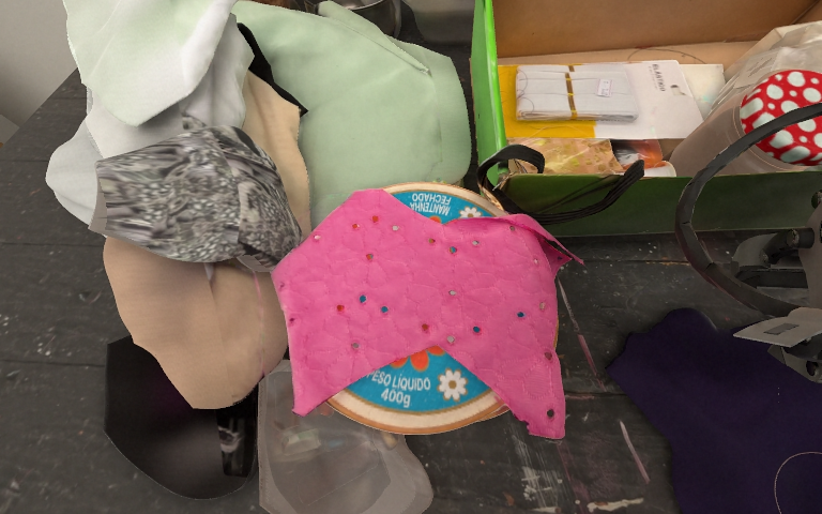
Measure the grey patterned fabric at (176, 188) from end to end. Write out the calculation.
Physical size ≈ 11.4 cm
Edges: (96, 177), (288, 204)
Size in pixels = √((288 − 96)² + (204 − 177)²) = 194 px
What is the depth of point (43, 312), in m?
0.265
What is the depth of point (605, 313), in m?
0.243
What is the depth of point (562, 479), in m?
0.197
